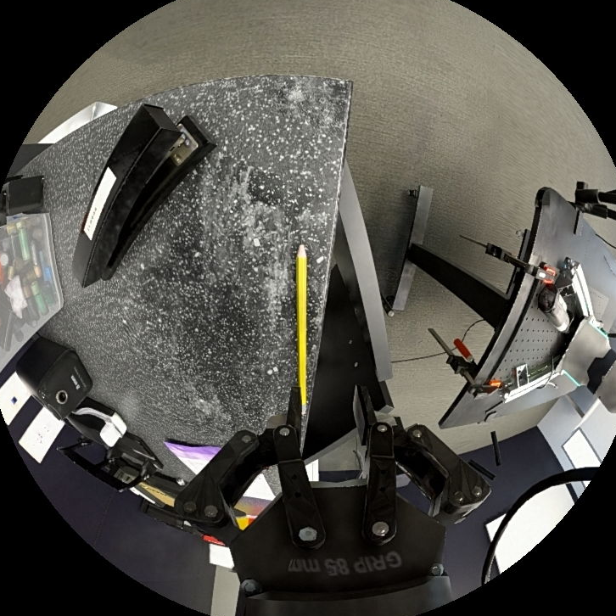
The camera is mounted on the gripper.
1. Check which of the spot at pixel (479, 217) and the black stapler located at (139, 172) is farther from the camera. Reply in plain English.
Looking at the spot at pixel (479, 217) and the black stapler located at (139, 172), the one further back is the spot at pixel (479, 217).
2. Find the real distance, not the image one, between the yellow pencil located at (300, 350) and the spot at pixel (479, 217). [m] Reply in plain English.
As the crow flies, the yellow pencil located at (300, 350) to the spot at pixel (479, 217) is 1.265 m.
3. Relative to the camera, is the spot at pixel (366, 288) farther off than the spot at pixel (228, 259)?
yep
